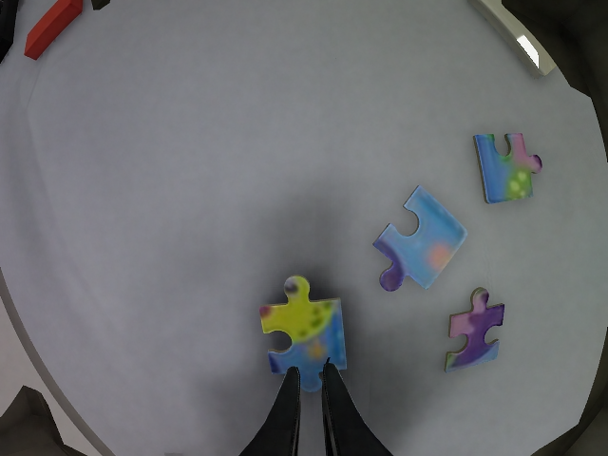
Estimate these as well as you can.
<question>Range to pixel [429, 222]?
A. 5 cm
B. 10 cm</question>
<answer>B. 10 cm</answer>
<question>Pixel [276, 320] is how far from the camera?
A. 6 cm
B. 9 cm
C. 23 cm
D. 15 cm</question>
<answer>B. 9 cm</answer>
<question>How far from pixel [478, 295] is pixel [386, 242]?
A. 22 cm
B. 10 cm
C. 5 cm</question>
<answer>C. 5 cm</answer>
